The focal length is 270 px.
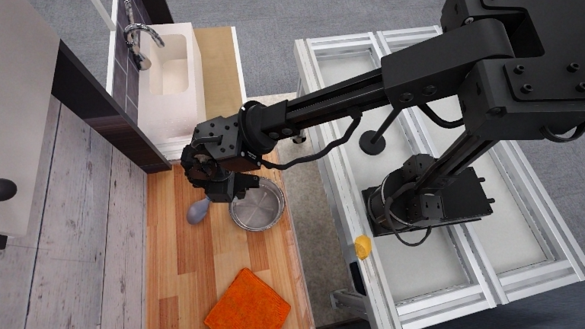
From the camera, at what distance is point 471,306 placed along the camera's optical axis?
1.504 feet

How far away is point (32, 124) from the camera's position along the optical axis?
0.195 m

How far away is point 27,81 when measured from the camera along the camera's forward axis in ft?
0.642

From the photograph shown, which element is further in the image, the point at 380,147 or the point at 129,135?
the point at 380,147

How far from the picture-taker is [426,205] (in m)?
0.360

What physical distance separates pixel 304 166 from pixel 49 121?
0.893 m

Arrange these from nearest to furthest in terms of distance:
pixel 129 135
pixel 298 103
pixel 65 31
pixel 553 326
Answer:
pixel 298 103 < pixel 129 135 < pixel 553 326 < pixel 65 31

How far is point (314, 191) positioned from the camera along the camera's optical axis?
1.076 meters

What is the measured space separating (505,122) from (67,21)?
6.034 ft

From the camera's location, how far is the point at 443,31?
0.607ft

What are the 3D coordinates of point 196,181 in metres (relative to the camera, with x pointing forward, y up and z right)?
(0.387, -0.025, -0.140)

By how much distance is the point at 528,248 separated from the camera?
54.8 cm

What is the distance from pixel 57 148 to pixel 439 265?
62.5 centimetres

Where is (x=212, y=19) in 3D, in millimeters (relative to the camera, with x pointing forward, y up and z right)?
(1404, 767, -421)

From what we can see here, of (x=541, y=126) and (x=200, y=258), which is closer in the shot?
(x=541, y=126)

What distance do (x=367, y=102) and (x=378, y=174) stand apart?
416 millimetres

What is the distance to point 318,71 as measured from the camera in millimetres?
635
